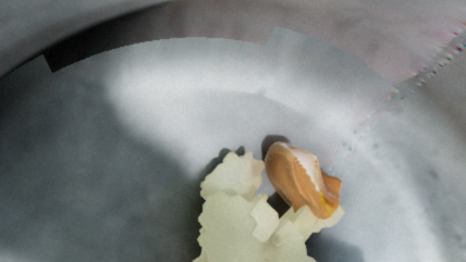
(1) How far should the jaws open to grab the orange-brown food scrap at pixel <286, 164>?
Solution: 1.2in
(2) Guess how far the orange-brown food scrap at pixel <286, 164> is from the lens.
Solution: 7.4in
